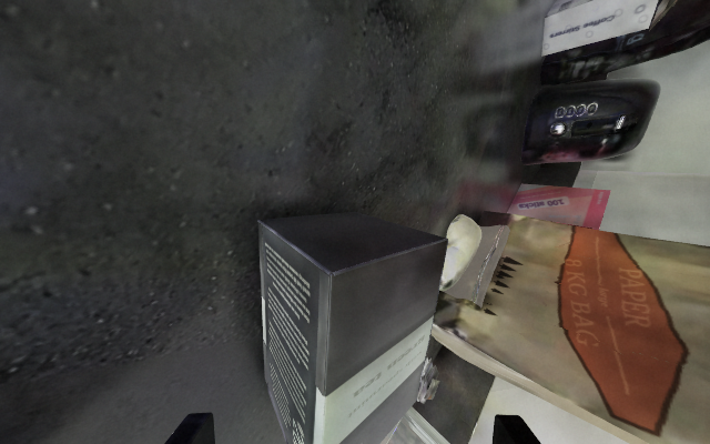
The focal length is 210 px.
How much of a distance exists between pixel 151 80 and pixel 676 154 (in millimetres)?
1040

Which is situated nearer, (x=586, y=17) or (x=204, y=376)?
(x=204, y=376)

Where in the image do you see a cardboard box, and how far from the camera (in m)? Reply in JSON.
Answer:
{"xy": [338, 322], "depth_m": 0.078}

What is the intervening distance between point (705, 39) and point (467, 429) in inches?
29.90

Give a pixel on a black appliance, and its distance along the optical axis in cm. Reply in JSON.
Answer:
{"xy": [589, 127], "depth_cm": 41.3}

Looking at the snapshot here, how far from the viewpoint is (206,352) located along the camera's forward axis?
131mm

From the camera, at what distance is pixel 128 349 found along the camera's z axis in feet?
0.346

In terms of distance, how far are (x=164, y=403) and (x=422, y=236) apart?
0.182m

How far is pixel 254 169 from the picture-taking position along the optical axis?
12.5 centimetres

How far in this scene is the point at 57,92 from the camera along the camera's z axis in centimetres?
7.6

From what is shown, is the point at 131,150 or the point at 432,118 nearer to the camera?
the point at 131,150

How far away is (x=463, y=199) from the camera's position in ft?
1.133

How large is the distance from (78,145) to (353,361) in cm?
14.2

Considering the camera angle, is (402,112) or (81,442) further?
(402,112)

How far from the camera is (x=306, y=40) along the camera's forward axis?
0.420 feet

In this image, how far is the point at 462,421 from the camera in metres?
0.359

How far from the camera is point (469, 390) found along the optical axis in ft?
1.259

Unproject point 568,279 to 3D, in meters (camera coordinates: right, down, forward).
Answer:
(0.300, 0.080, 0.289)

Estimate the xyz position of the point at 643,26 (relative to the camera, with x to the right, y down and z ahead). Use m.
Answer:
(0.494, -0.335, 0.352)
